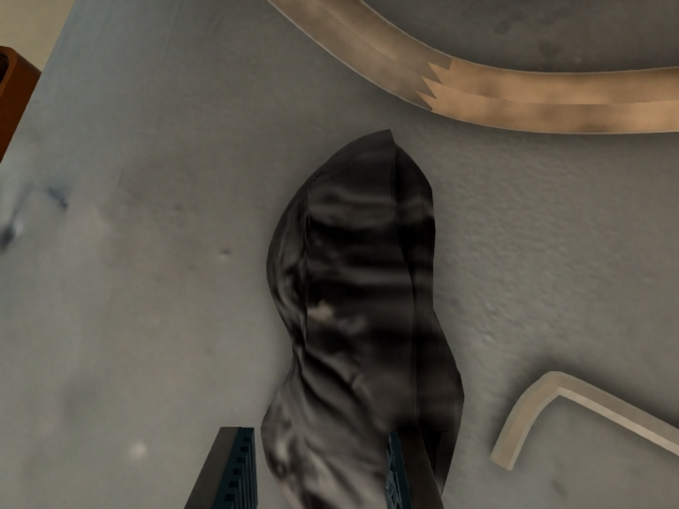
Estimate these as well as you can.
1. Work out which of pixel (288, 499) and the black rag at (367, 327) is closer to the camera.
the black rag at (367, 327)
2. Check whether pixel (407, 84) lies at a greater depth than pixel (314, 403). (yes/no)
yes
3. How far apart, point to point, are the black rag at (367, 327) and pixel (675, 441)?
0.096 metres
4. For this image, determine the depth of pixel (435, 418).
0.133 metres
